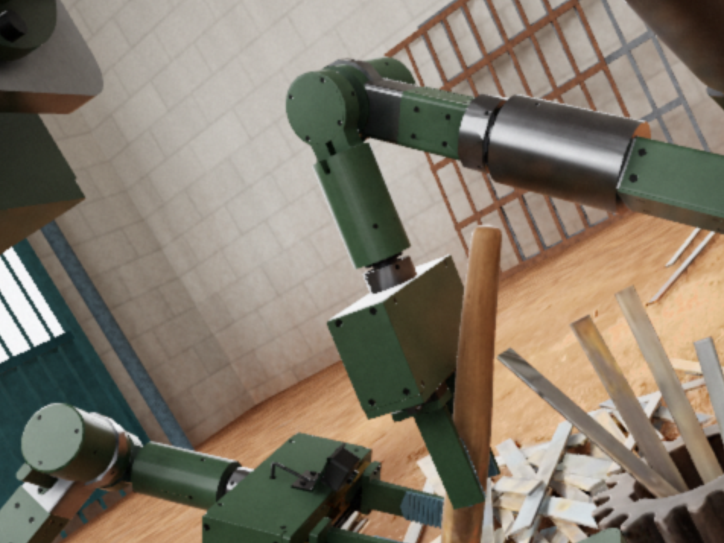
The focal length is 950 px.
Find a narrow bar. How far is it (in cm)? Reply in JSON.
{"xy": [694, 429], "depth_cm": 86.2}
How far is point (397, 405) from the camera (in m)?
0.608
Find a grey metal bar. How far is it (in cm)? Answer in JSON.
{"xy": [712, 382], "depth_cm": 84.2}
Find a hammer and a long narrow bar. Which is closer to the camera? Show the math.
Hammer: pixel (482, 364), depth ≈ 65.2 cm
Long narrow bar: pixel (593, 431), depth ≈ 87.2 cm
Comparison: 65.2 < 87.2
Closer to the camera: hammer
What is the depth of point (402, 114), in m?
0.648
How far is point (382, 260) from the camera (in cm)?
65.6
